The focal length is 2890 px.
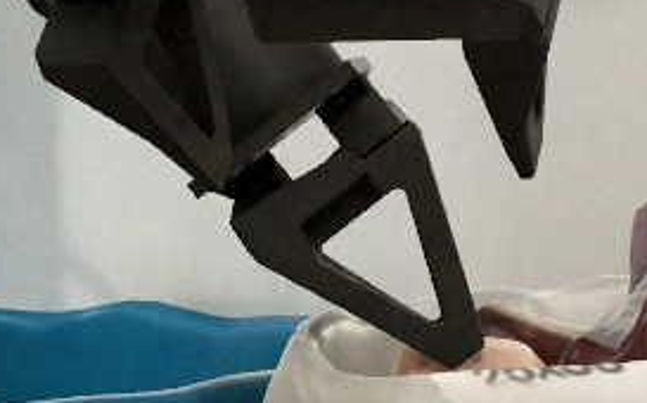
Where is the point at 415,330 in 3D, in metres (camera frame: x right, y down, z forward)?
(0.030, 0.042, 0.948)

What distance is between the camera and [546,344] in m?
1.015

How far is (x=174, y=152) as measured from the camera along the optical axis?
73.7 cm

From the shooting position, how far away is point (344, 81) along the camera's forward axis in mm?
914

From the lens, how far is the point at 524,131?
70.8cm

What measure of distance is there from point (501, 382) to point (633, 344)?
3.87 inches

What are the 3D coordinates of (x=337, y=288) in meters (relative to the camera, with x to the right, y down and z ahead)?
(0.005, 0.028, 0.941)

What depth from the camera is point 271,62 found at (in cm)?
94.0

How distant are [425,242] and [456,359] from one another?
0.041m

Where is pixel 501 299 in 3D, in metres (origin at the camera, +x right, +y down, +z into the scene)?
(0.066, 0.036, 1.071)

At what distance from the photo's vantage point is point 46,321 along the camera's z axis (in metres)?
1.386

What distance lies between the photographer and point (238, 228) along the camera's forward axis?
0.934 m

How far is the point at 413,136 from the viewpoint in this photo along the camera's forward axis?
929 millimetres

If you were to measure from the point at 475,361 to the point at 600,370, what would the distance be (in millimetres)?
70

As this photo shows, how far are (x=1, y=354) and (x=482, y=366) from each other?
472 millimetres

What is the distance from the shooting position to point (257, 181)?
969 mm
